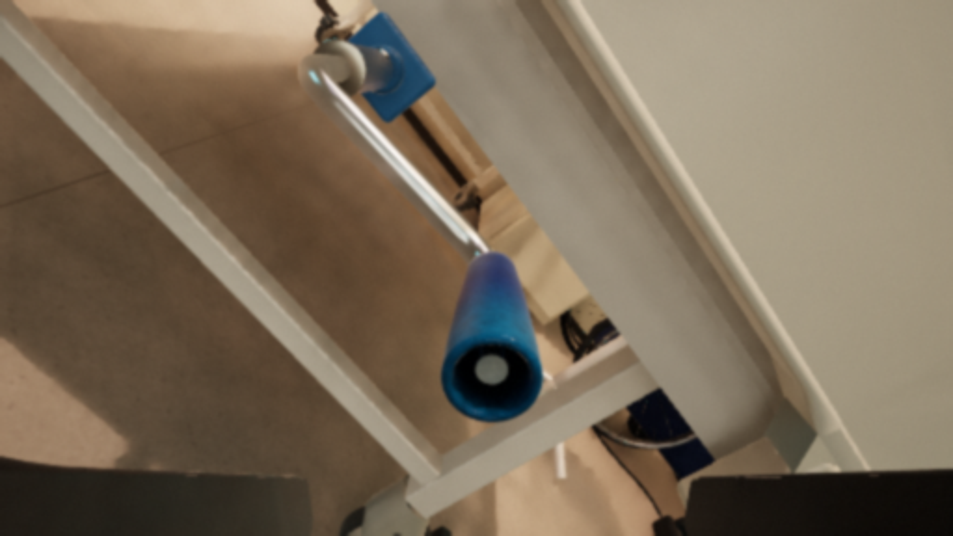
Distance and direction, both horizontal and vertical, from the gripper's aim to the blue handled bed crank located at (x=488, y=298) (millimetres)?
Pointing the fingers straight at the blue handled bed crank located at (x=488, y=298) calls for a shift of 1 millimetre to the left and 20 millimetres up.
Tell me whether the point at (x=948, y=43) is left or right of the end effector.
To line up with the point at (x=948, y=43), the gripper must shift right.
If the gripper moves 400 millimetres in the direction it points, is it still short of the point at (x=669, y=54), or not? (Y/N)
N
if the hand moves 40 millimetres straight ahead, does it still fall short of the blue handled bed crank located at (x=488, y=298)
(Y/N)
Y
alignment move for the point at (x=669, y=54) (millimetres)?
Relative to where the gripper currently aims, the point at (x=669, y=54) lies 95 millimetres to the right and 88 millimetres up.
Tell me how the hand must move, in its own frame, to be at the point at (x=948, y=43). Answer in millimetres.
In the end effector's own frame, reaching the point at (x=948, y=43) takes a move of 237 millimetres to the right, 93 millimetres up and 212 millimetres forward.
